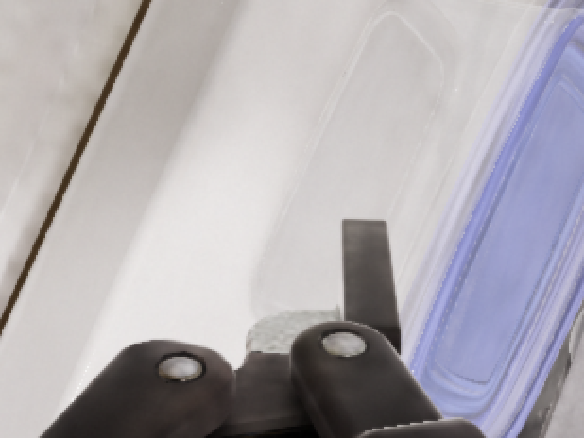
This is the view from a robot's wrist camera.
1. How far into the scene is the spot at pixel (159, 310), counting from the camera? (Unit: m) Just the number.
0.321
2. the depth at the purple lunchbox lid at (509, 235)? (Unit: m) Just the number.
0.339
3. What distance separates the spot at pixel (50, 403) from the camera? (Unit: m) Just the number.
0.307
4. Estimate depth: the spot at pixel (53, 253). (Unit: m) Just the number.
0.320
